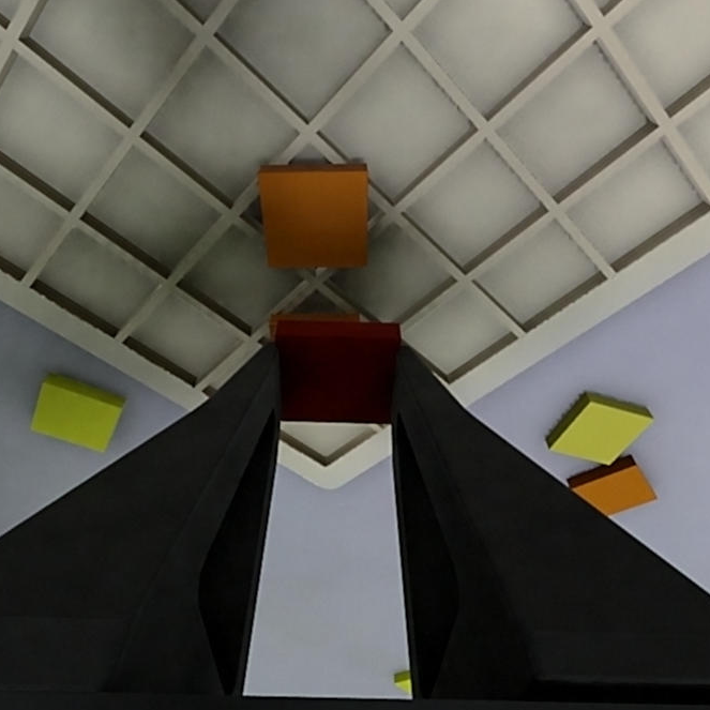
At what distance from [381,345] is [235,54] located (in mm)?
70

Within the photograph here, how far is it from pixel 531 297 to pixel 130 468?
12.5cm

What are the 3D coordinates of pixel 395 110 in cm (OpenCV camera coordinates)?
(0.9, -5.8, 12.0)

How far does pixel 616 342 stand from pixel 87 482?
0.518ft

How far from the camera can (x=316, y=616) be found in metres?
0.29

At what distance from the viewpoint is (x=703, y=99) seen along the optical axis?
11.5 centimetres

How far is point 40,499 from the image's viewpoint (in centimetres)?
22.0

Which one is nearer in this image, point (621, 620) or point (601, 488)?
point (621, 620)

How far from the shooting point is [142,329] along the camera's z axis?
16.1 cm

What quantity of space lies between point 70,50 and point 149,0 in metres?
0.02

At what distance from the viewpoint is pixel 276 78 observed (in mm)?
115

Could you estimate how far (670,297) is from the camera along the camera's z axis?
15.7 centimetres

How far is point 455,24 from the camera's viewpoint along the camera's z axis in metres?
0.11

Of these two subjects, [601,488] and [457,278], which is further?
[601,488]

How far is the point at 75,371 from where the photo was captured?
0.573 feet

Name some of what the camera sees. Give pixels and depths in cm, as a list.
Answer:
- red square tile [315, 359]: 11.0 cm
- orange square tile [303, 200]: 12.4 cm
- yellow square tile [599, 416]: 18.1 cm

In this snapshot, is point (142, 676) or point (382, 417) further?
point (382, 417)

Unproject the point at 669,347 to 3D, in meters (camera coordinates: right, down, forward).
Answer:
(0.100, -0.003, 0.170)
